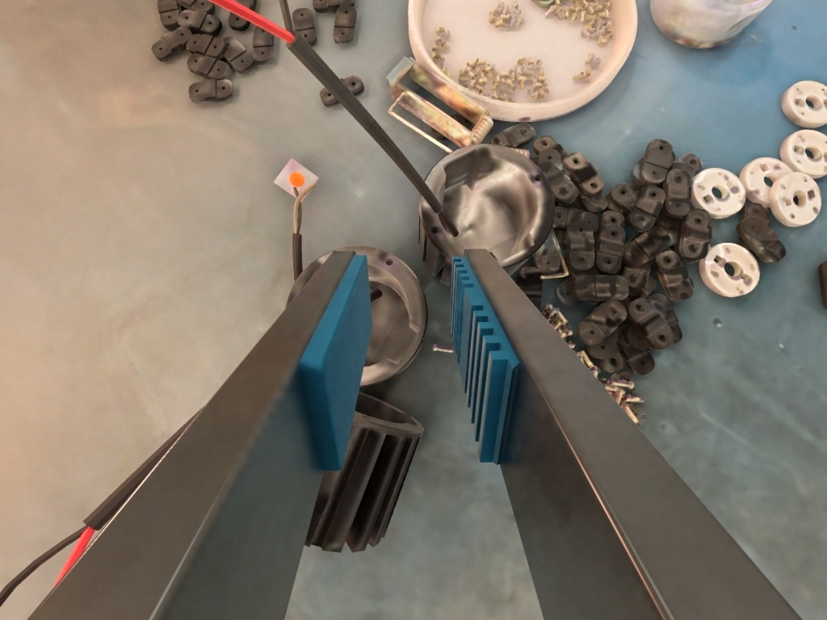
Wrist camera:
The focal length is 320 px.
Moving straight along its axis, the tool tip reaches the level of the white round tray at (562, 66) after 12.9 cm.
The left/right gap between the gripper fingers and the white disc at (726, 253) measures 14.9 cm to the right.
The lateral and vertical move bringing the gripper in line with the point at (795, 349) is 17.6 cm to the right and 4.7 cm down.
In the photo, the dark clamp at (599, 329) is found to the right of the gripper.
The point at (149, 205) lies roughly 15.9 cm from the fingertips.
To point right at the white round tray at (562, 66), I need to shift 8.1 cm to the right and 7.3 cm up.
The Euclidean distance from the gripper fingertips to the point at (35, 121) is 23.7 cm.
